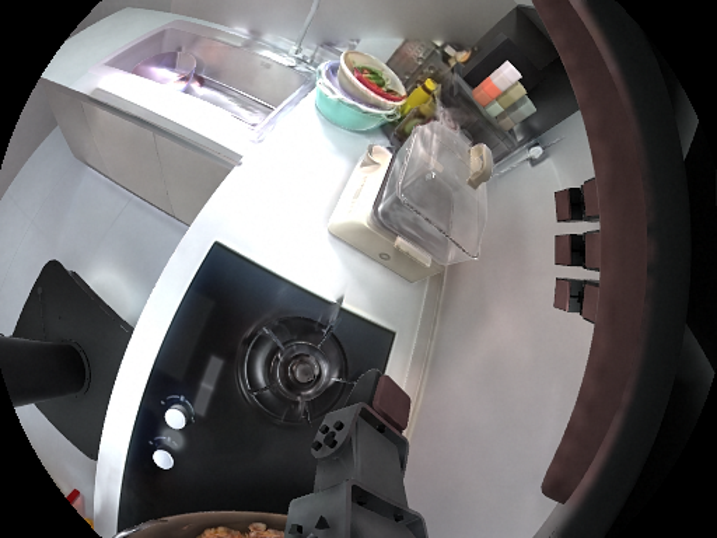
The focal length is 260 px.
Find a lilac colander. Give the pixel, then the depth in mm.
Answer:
[331, 77], 672 mm

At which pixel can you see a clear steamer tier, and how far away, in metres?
[413, 231], 0.485 metres

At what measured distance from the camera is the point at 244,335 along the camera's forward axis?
1.403ft

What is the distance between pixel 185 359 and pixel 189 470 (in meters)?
0.219

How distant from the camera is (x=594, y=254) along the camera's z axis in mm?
120

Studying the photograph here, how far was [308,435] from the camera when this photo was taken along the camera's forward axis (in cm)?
42.1

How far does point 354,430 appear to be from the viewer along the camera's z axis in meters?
0.081

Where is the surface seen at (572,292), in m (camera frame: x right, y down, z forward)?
(0.168, 0.018, 0.152)

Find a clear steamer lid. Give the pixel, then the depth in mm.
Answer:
(439,153), 403 mm

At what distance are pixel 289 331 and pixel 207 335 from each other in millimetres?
156

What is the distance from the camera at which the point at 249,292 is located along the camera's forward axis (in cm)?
45.6

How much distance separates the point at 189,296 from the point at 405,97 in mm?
784

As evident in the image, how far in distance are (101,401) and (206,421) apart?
23.57 inches

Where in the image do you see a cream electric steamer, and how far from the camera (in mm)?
(347, 226), 531 mm

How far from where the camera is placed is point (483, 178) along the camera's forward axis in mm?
398

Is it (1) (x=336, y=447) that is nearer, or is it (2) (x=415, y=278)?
(1) (x=336, y=447)

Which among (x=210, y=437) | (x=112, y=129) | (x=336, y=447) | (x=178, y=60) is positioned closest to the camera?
(x=336, y=447)

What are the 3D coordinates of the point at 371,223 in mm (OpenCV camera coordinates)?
(26, -90, 500)

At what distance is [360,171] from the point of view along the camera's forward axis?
0.600 meters

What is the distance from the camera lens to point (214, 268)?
0.435 meters

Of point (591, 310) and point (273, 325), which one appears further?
point (273, 325)
